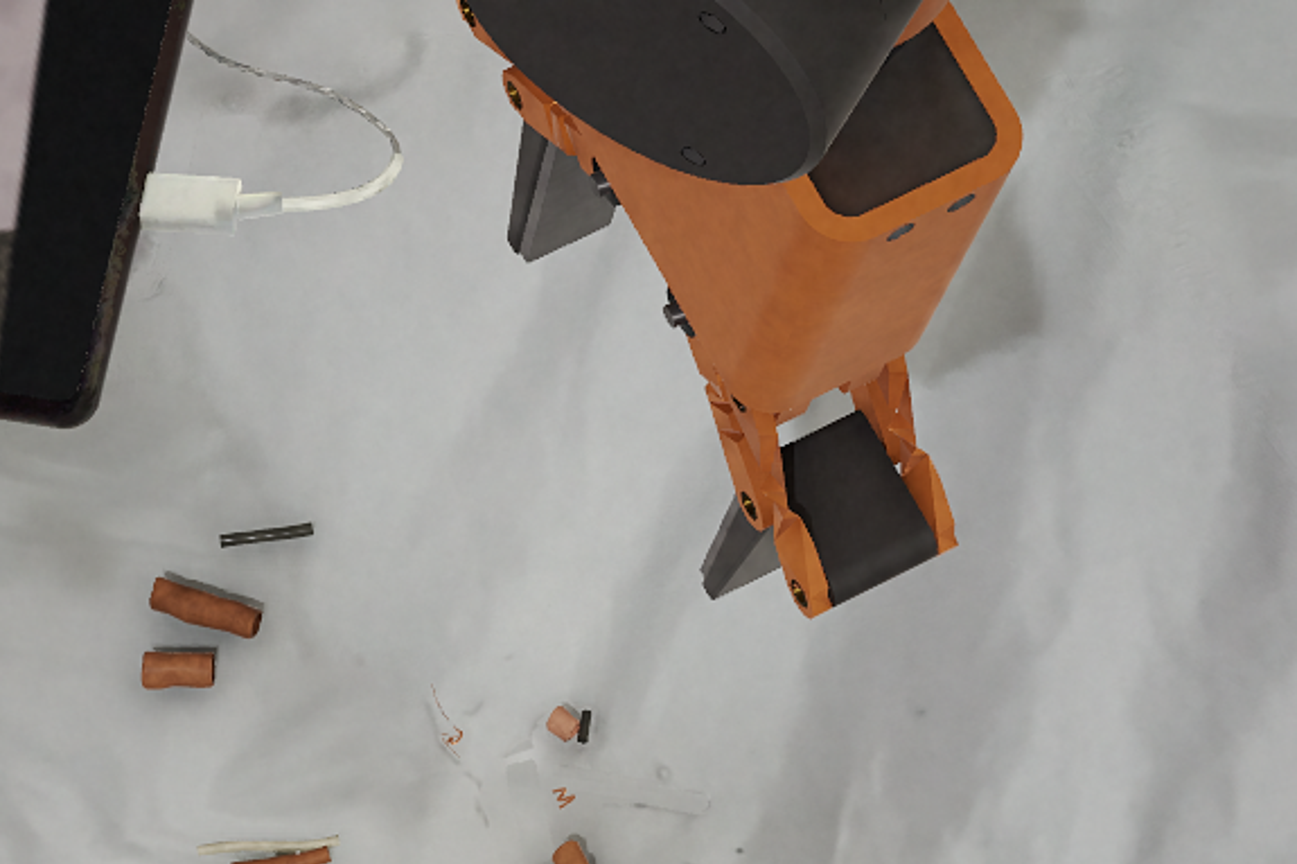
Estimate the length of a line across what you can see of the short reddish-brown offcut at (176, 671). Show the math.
Real size ≈ 1.7 cm
Endpoints: (142, 671), (213, 671)
Apparent size = 213 - 142 = 71 px
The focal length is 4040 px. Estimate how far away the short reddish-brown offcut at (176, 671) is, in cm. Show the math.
Distance from the camera = focal length * real size / apparent size = 4040 * 1.7 / 71 = 96.7 cm
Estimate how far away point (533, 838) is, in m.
0.955
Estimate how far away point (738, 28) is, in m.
0.475
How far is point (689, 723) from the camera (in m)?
0.968
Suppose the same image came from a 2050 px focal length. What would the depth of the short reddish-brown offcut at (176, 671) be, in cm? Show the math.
Distance from the camera = focal length * real size / apparent size = 2050 * 1.7 / 71 = 49.1 cm
